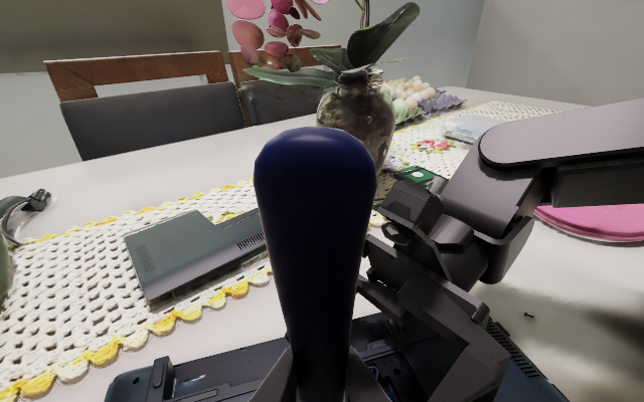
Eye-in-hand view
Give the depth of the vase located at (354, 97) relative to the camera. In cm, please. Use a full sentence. The z-distance from the camera to the vase located at (354, 97) is 51.6 cm.
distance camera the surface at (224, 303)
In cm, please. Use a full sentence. The camera sees the surface at (224, 303) at a depth of 35.3 cm.
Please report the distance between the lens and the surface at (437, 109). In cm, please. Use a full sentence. The surface at (437, 109) lies at roughly 104.6 cm from the camera.
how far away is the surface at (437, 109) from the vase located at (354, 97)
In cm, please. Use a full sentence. The vector from the vase located at (354, 97) to the surface at (437, 109) has a length of 64.6 cm.
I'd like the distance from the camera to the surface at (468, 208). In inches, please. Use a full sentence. The distance between the lens and the surface at (468, 208) is 9.7 in.
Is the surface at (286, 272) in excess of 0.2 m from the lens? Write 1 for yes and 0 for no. 0
